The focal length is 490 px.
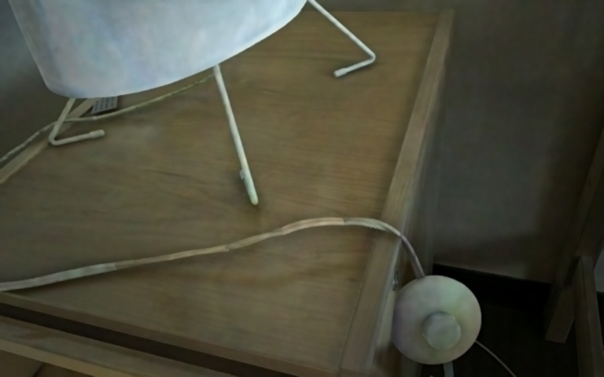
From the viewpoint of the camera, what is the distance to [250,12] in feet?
1.256

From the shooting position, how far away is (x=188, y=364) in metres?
0.336

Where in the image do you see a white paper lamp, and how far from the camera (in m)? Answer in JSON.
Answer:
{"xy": [177, 40], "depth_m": 0.349}

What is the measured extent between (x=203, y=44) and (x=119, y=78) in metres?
0.064

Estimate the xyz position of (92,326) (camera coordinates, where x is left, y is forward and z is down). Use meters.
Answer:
(0.160, 0.376, 0.105)

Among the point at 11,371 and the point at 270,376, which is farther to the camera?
the point at 11,371

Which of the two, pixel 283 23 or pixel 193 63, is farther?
pixel 283 23

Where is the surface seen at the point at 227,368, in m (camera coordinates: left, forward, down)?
(0.051, 0.335, 0.123)

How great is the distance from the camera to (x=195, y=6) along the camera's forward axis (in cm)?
34.6

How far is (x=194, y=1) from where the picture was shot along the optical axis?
0.343 m

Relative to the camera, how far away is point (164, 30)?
13.43 inches

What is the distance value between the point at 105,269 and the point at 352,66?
1.137ft

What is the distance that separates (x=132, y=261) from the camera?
0.359m

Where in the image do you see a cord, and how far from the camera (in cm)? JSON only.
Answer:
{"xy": [110, 115], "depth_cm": 54.0}

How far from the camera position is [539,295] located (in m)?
1.098

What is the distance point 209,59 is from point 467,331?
278mm

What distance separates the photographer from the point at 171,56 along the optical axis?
1.156 feet

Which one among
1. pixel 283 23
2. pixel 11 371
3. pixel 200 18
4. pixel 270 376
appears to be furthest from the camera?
pixel 11 371

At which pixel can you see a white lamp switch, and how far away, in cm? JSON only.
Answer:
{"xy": [446, 309], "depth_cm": 35.6}
